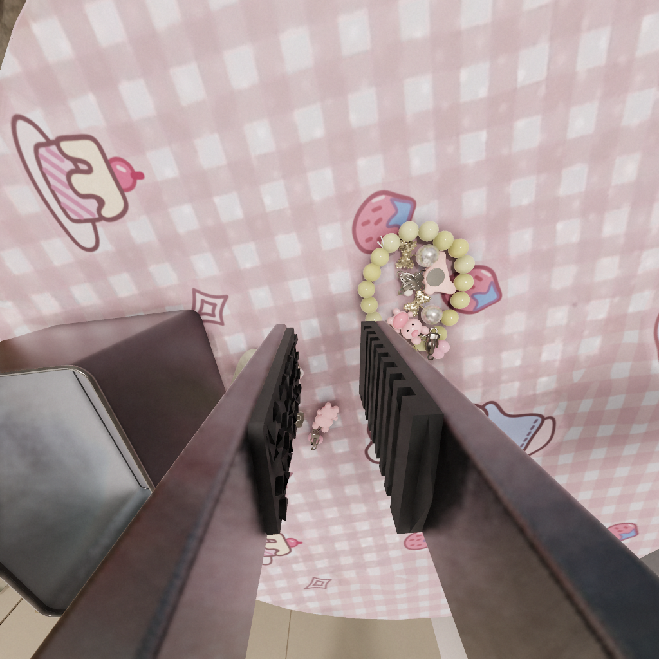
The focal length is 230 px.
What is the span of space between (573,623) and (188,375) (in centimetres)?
13.8

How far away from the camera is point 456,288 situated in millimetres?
127

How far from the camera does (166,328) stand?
0.360ft

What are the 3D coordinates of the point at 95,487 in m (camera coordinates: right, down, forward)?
(-0.158, 0.107, 0.154)

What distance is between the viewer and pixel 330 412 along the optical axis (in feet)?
0.506

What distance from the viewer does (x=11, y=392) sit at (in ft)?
0.395

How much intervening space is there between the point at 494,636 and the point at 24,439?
0.687 ft

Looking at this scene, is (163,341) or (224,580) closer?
(224,580)

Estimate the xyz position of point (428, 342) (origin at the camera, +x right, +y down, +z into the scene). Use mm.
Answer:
(56, 7, 129)

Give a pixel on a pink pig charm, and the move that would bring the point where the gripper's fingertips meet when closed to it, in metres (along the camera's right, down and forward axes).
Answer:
(413, 329), offset (0.046, -0.009, 0.059)

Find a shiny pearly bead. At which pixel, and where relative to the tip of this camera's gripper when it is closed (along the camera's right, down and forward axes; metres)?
(427,251), offset (0.049, -0.048, 0.047)

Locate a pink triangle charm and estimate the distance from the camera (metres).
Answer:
(436, 271), 0.124 metres

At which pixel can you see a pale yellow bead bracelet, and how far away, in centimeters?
[410,233], 11.3 centimeters

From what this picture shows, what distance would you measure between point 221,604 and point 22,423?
18.9 cm

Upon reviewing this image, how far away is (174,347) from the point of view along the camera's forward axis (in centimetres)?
11.2

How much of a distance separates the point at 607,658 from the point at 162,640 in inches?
0.98

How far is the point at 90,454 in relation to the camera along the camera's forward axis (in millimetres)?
153

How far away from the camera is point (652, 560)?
10.82 inches

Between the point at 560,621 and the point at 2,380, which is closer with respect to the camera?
the point at 560,621

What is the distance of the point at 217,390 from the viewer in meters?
0.145

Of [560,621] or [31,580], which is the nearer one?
[560,621]
